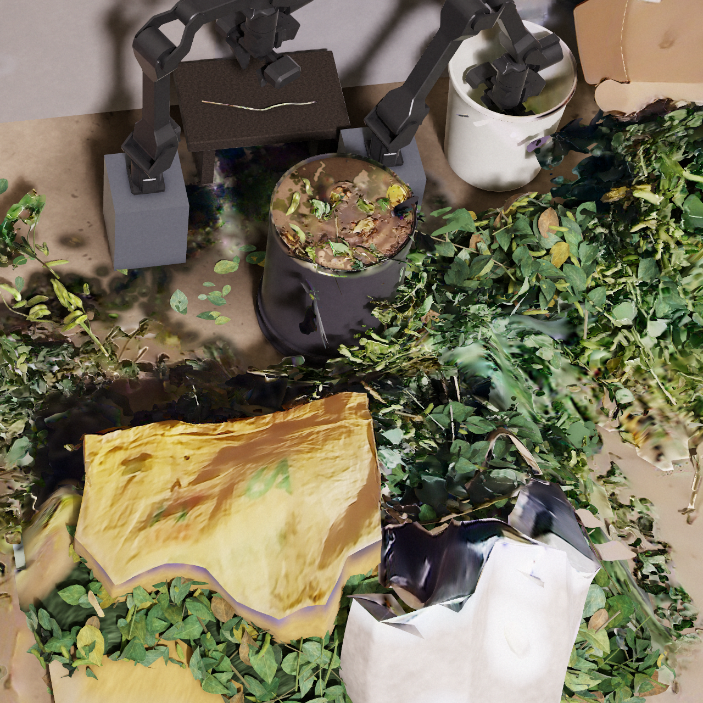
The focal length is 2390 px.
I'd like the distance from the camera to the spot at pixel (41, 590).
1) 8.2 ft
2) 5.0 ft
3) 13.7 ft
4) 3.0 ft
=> 3)
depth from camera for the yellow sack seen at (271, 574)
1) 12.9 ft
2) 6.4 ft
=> 1)
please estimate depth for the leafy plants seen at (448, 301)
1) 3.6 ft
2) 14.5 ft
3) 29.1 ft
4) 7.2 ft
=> 2)
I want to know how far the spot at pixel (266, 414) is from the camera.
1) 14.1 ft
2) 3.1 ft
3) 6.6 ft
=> 1)
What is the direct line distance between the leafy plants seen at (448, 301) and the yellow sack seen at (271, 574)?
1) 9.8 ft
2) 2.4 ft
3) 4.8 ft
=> 2)
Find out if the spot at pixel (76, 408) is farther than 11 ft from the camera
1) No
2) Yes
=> 2)
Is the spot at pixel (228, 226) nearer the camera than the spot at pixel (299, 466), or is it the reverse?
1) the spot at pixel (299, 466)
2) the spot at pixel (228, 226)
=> 1)
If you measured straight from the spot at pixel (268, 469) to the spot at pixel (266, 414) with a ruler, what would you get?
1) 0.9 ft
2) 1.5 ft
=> 1)
